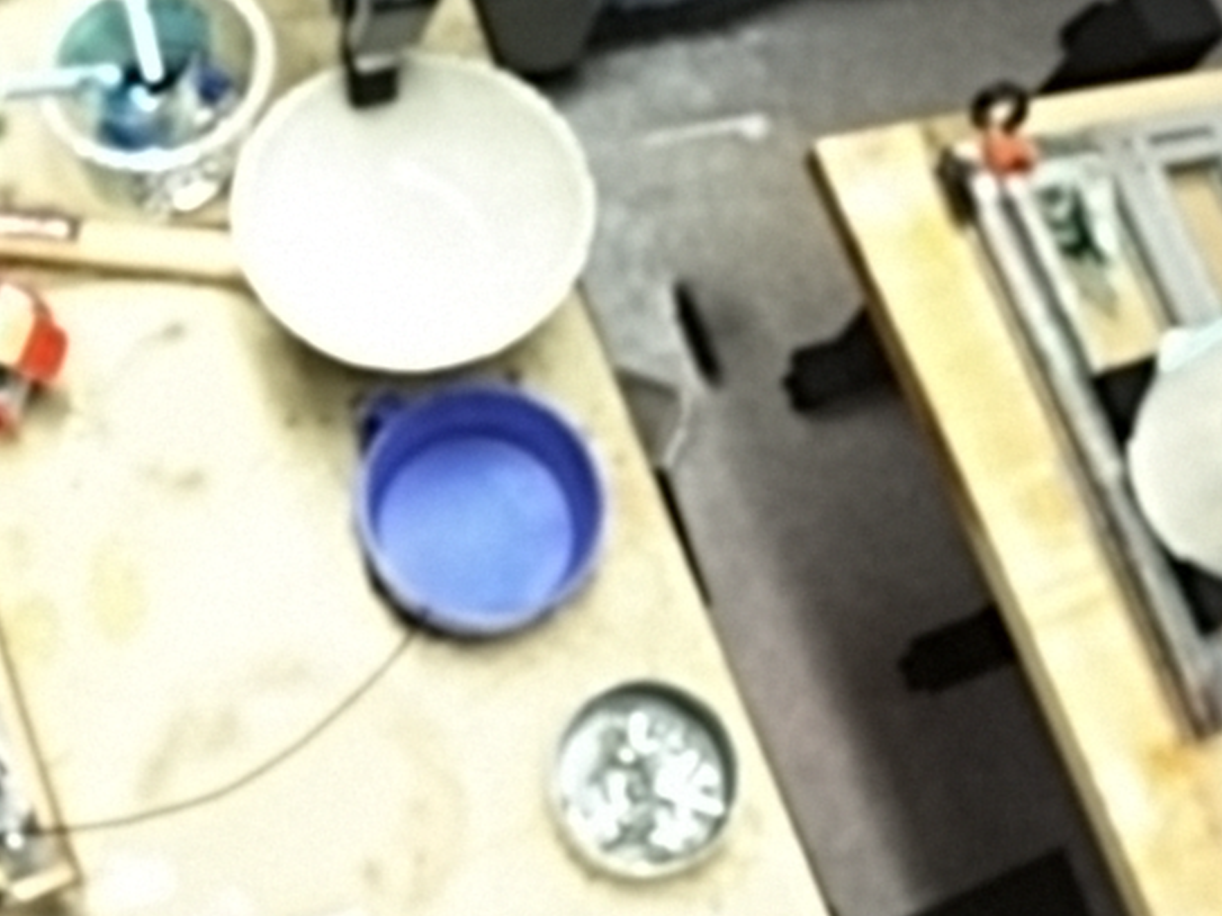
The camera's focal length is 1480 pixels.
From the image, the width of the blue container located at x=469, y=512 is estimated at 4 inches.
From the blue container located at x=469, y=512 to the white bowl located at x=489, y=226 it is 5 inches.
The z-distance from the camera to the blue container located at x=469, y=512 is 26 inches.
